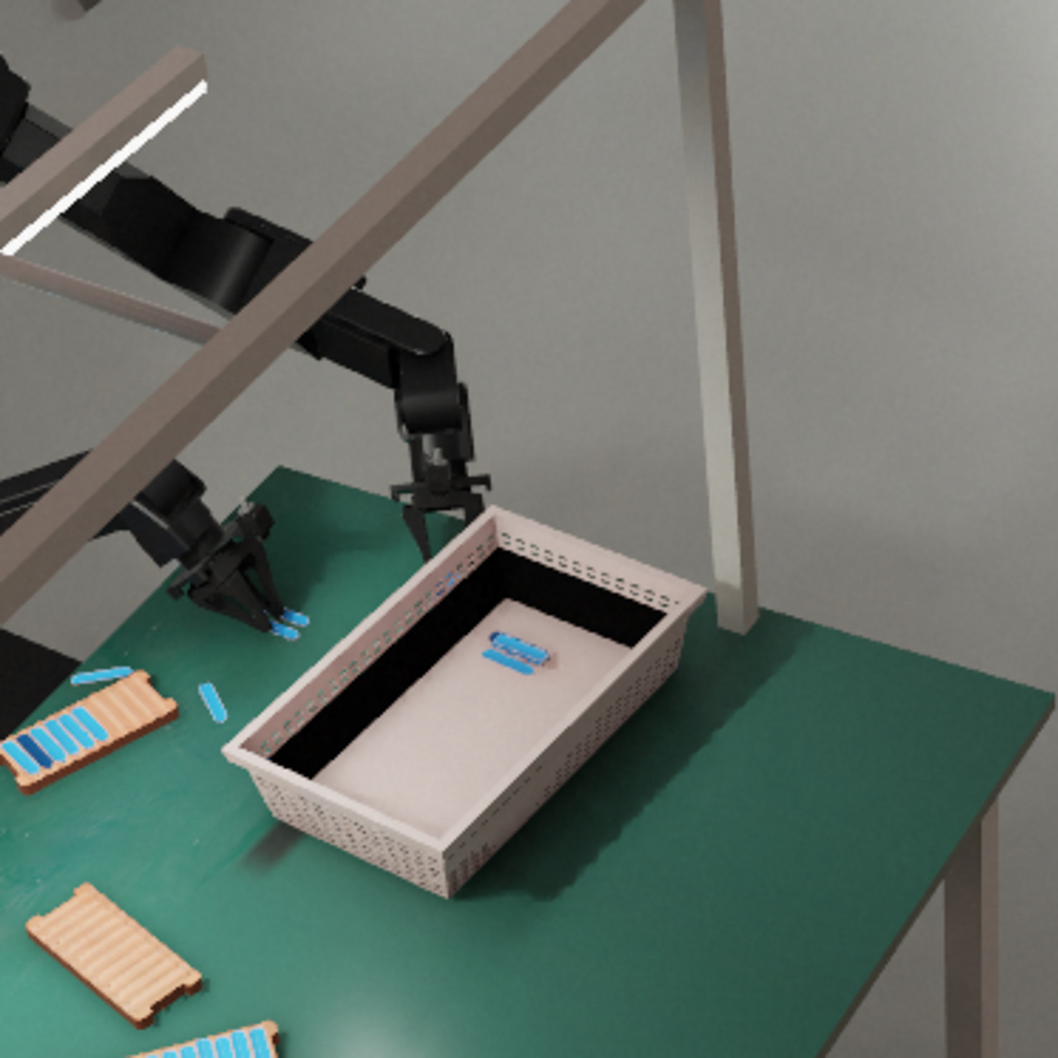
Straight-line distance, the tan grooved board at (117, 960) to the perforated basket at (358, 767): 0.32 m.
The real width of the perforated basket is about 0.26 m.
